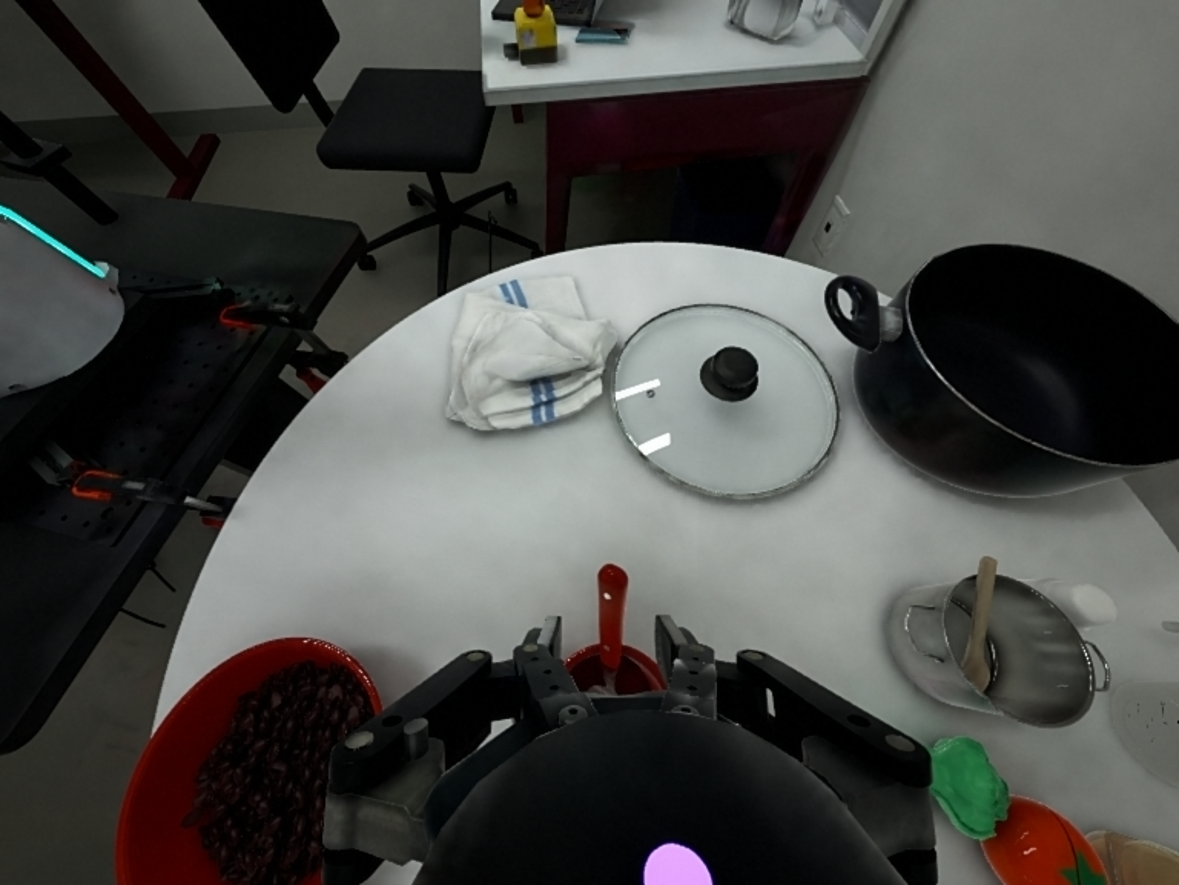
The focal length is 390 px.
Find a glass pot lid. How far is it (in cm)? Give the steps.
Location: (760, 432)
Edges: (620, 348), (830, 453)
Apparent size = √((830 - 620)² + (453 - 348)²) = 235 px
Real size ≈ 24.6 cm
Distance from the camera = focal length · real size / apparent size = 390 · 24.6 / 235 = 40.8 cm
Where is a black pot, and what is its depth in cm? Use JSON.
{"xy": [1036, 346], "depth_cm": 44.2}
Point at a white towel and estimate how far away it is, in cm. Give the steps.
Location: (535, 357)
Edges: (451, 352), (609, 352)
Apparent size = 609 - 451 = 158 px
Real size ≈ 18.2 cm
Distance from the camera = focal length · real size / apparent size = 390 · 18.2 / 158 = 44.9 cm
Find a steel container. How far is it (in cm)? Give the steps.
Location: (1047, 684)
Edges: (982, 711), (1017, 580)
Apparent size = √((1017 - 982)² + (711 - 580)²) = 136 px
Real size ≈ 9.7 cm
Distance from the camera = focal length · real size / apparent size = 390 · 9.7 / 136 = 27.8 cm
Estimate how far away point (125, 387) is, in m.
0.423
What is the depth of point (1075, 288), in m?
0.397
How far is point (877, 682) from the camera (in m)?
0.324
